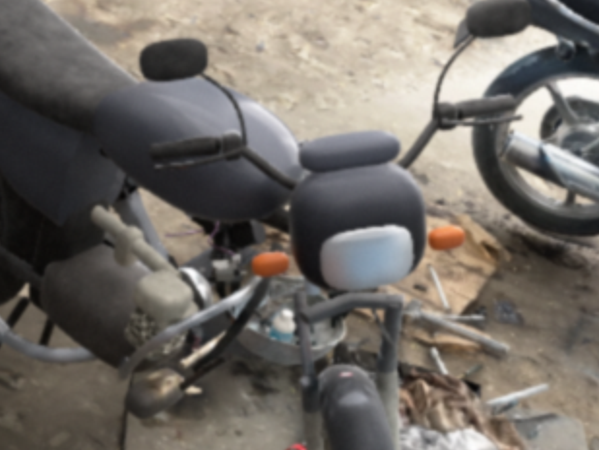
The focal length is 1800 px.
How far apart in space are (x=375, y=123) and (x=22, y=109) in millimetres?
2062

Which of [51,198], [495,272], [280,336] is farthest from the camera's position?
[495,272]

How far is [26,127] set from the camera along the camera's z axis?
3.69 meters

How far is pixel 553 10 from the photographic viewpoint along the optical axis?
4.80 metres

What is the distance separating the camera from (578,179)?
494.4cm

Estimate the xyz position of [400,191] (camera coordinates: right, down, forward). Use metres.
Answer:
(0.180, -0.060, 3.205)

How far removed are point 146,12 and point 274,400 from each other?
6.165 feet

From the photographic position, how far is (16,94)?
364.2cm

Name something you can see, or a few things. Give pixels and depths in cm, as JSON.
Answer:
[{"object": "brown rag", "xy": [466, 410], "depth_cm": 425.0}]

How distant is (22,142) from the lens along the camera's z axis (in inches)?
145.90

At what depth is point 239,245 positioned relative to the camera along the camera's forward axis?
168.04 inches

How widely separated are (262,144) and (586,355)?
5.733 ft

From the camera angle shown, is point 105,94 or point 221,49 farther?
point 221,49

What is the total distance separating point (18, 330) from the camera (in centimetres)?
426.3

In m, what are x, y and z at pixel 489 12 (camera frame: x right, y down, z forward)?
(0.347, -0.388, 3.288)

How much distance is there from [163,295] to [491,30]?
2.731 ft

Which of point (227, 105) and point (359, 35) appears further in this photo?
point (359, 35)

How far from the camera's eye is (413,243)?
3.23 metres
